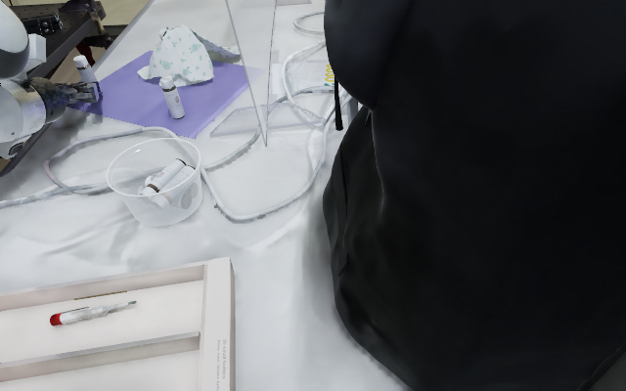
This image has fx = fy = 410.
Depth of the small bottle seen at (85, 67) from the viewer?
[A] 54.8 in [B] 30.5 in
[B]
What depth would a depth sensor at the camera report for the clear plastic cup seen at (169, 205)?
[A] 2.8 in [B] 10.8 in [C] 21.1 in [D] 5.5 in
[C]
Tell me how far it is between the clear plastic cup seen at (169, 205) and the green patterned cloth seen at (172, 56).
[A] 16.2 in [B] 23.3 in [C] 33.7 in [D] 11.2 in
[A]
